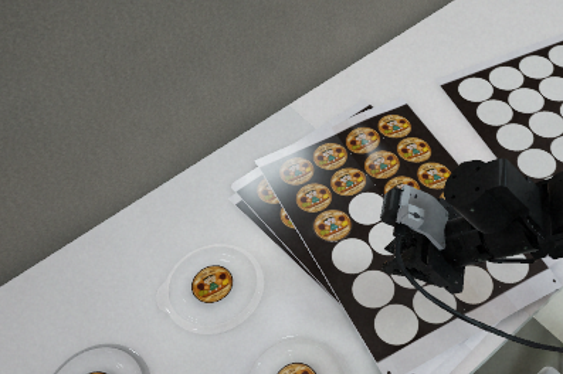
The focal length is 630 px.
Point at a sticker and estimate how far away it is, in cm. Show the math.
Position in the image: (324, 225)
Endpoints: (311, 225), (351, 225)
Span in the image = 351 - 311 = 40 px
Actual span ≈ 6.4 cm
Distance = focal length · actual span / span in the image = 630 · 6.4 / 40 = 100.8 cm
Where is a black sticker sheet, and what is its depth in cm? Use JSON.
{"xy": [463, 350], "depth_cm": 88.7}
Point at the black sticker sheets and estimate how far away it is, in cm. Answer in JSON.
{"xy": [272, 214], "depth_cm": 103.4}
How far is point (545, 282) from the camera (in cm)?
94.0
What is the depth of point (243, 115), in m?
1.118
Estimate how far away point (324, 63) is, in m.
1.181
